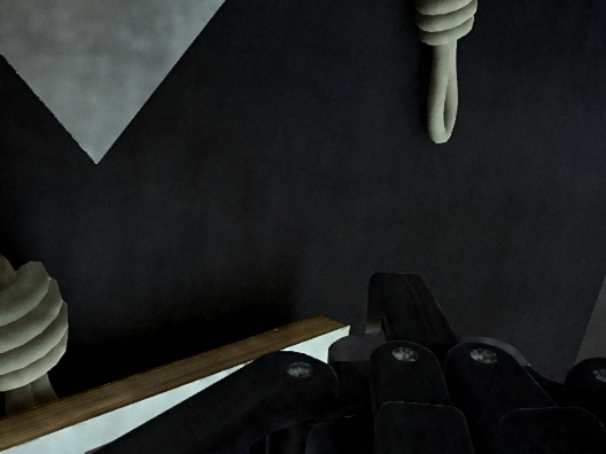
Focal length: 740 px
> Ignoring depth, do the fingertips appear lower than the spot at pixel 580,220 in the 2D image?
Yes.
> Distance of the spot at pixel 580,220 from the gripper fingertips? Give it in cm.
approx 24.9 centimetres
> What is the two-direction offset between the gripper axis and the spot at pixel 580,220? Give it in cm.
The in-plane displacement from the gripper axis to the spot at pixel 580,220 amounts to 13.5 centimetres to the right and 4.4 centimetres down.
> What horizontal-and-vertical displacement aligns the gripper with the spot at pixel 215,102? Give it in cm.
Translate 4.1 centimetres to the left and 4.6 centimetres up.
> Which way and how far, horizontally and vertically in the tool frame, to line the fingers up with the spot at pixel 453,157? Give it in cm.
To center the spot at pixel 453,157 on the tool axis, the gripper moves 3.9 centimetres to the right and 1.3 centimetres up.
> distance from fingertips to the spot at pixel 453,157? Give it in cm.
About 10.8 centimetres.
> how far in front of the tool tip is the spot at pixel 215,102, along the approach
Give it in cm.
Looks like 1.3 centimetres.
